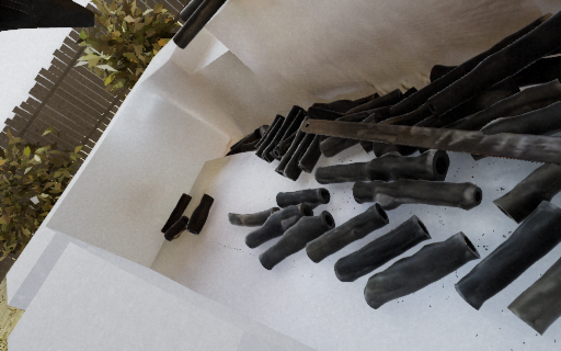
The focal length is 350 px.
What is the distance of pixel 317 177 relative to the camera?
239 millimetres

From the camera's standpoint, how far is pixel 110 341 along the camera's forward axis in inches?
3.70

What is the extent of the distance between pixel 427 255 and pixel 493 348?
0.127 feet

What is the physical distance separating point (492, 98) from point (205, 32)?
291 mm

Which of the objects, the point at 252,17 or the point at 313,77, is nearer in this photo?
the point at 252,17

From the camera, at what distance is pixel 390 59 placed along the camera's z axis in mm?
242

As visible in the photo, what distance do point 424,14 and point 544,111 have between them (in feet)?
0.293

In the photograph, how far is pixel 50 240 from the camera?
10.83 inches

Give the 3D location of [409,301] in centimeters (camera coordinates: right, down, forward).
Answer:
(5.8, 5.7, 16.0)

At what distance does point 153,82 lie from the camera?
0.400 meters

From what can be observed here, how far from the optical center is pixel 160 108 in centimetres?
42.2

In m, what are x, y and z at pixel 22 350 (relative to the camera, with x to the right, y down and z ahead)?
(-0.114, 0.077, 0.157)

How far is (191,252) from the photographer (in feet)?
1.116

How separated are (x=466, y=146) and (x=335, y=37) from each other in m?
0.121

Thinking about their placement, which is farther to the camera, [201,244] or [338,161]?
[201,244]

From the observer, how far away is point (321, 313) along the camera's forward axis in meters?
0.191

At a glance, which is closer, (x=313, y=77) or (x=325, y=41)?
(x=325, y=41)
